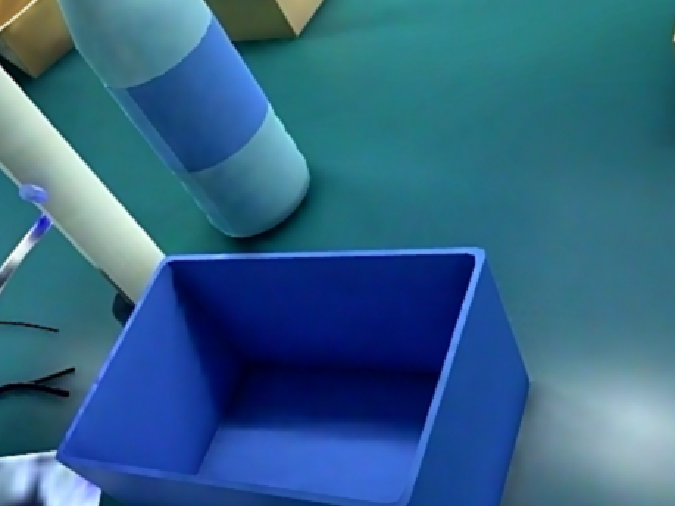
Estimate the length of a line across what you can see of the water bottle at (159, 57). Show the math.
Real size ≈ 6.8 cm
Edges: (108, 91), (217, 19)
Size in pixels = sqrt((217 - 108)^2 + (91 - 19)^2) = 131 px
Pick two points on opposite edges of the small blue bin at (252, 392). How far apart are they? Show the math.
Real size ≈ 18.0 cm
Edges: (111, 350), (519, 431)
Size in pixels = sqrt((519 - 111)^2 + (431 - 350)^2) = 416 px
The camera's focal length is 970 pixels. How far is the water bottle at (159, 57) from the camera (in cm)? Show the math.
Distance = focal length * real size / size in pixels = 970 * 6.8 / 131 = 50.4 cm
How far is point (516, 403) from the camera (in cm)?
39.8
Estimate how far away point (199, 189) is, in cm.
54.8
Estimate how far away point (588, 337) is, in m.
0.415
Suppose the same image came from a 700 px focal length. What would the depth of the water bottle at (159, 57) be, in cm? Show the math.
Distance = focal length * real size / size in pixels = 700 * 6.8 / 131 = 36.3 cm
